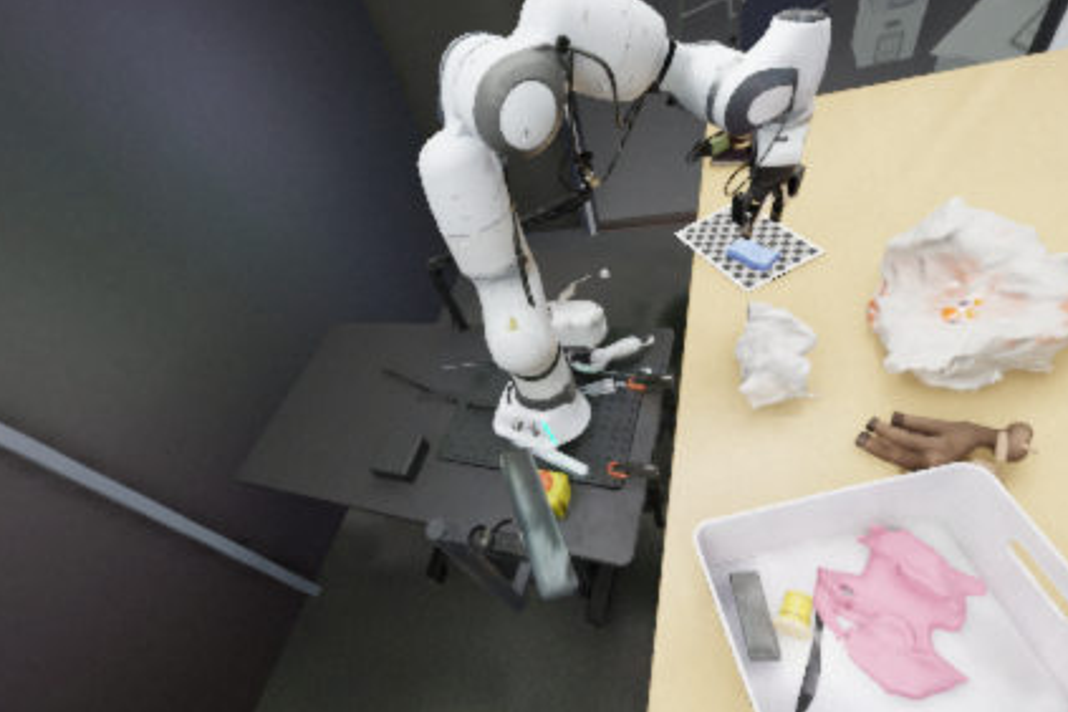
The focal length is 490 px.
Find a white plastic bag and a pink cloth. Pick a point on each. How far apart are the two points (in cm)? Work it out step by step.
White plastic bag: at (960, 243), depth ≈ 86.5 cm
Pink cloth: at (907, 660), depth ≈ 65.4 cm
Difference across the image ≈ 67.9 cm
Depth difference = 86.5 - 65.4 = 21.1 cm
Total distance = √(difference across the image² + depth difference²) = √(67.9² + 21.1²) = 71.1 cm
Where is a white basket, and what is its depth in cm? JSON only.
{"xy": [1013, 688], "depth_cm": 62.5}
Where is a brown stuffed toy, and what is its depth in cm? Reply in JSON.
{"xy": [907, 450], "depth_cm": 80.5}
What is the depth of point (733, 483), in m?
0.897
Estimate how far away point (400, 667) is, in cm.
187.4
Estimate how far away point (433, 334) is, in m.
1.481
